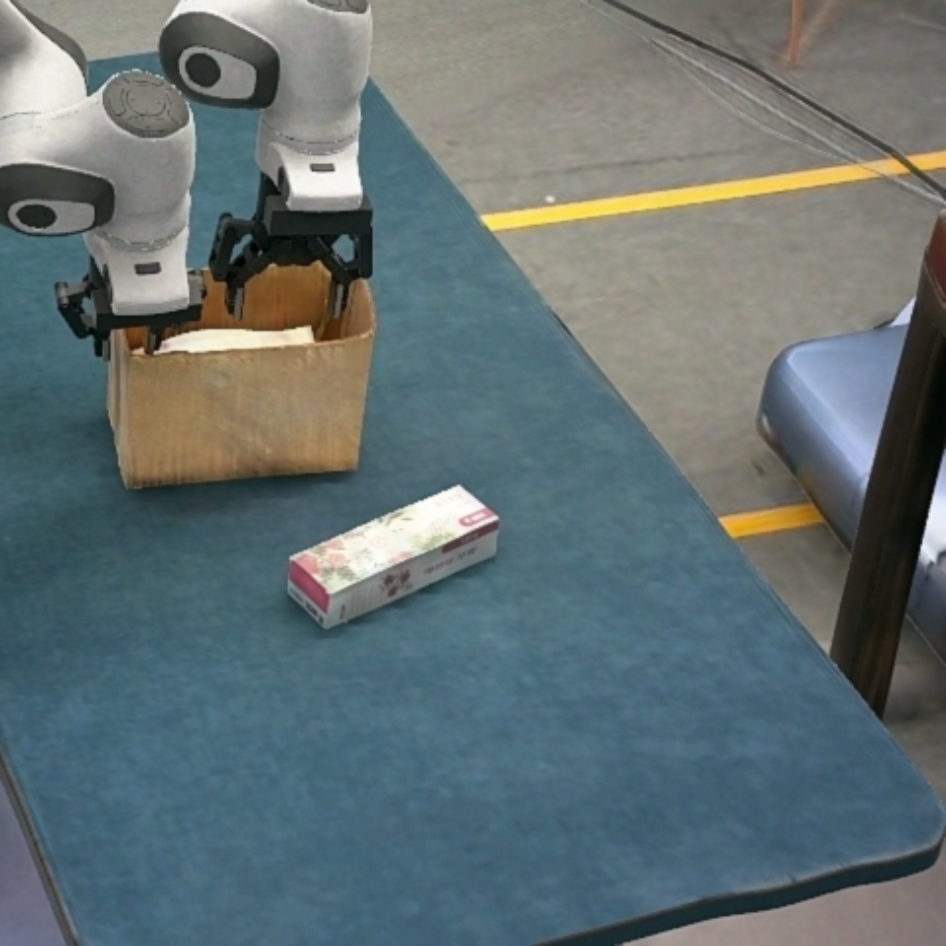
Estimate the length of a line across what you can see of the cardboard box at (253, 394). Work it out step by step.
Real size ≈ 24.7 cm
Edges: (110, 424), (368, 371)
Size in the image = √((368 − 110)² + (424 − 371)²) = 263 px
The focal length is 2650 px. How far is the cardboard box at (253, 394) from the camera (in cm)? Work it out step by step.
Depth = focal length × real size / size in the image = 2650 × 24.7 / 263 = 248.9 cm
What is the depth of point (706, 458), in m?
3.792
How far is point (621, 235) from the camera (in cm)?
424.9
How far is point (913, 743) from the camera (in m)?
3.342
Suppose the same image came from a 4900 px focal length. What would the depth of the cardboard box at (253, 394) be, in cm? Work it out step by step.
Depth = focal length × real size / size in the image = 4900 × 24.7 / 263 = 460.2 cm
